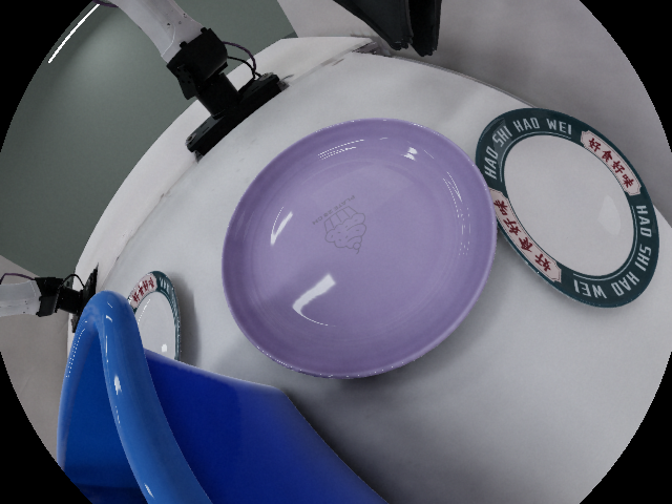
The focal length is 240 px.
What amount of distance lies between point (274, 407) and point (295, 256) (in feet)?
0.351

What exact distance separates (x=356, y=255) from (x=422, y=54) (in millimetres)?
150

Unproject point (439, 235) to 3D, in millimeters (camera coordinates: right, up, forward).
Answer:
(67, 11, 146)

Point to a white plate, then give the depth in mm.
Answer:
[604,206], 101 mm

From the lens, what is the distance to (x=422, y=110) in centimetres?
20.6

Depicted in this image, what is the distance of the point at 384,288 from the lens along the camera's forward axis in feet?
0.478

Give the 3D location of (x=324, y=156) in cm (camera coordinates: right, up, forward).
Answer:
(-1.0, 8.7, 20.9)

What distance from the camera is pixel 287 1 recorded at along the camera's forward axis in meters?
0.376

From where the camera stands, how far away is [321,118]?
0.256m

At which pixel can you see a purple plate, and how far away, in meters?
(355, 269), 0.158 meters

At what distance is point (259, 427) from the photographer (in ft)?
0.282

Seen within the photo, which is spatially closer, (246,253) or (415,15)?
(415,15)

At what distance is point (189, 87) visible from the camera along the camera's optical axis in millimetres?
259

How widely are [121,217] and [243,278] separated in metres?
0.530

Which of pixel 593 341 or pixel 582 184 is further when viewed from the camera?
pixel 582 184

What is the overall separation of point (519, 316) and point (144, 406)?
0.173 m

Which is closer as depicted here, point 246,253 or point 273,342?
point 273,342

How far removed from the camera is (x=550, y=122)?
0.446 feet

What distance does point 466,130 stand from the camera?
178 millimetres
